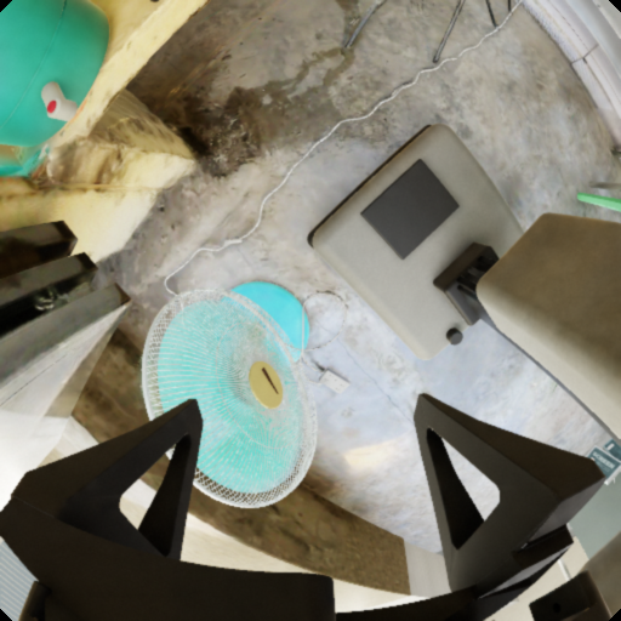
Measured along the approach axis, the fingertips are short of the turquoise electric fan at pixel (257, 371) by 0.353 meters.
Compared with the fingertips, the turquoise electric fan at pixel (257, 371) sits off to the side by 0.088 meters to the left.
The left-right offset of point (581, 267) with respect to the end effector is 0.256 meters to the right.
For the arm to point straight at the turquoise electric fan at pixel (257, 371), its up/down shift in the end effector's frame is 0.226 meters down.
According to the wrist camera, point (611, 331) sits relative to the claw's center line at 0.015 meters up.
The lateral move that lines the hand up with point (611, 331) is 0.220 meters to the right.
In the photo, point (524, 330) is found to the right of the gripper.
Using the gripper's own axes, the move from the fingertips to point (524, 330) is 0.213 meters to the right, 0.029 meters down and 0.119 meters forward.
